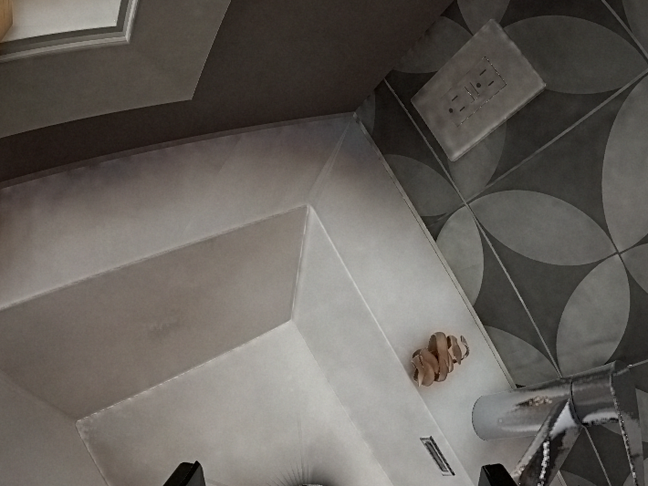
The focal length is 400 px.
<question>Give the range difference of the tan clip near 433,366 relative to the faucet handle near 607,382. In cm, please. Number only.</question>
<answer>8.2</answer>
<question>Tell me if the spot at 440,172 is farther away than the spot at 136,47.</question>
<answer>yes</answer>
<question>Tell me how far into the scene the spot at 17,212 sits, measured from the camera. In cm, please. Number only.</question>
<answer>23.1</answer>
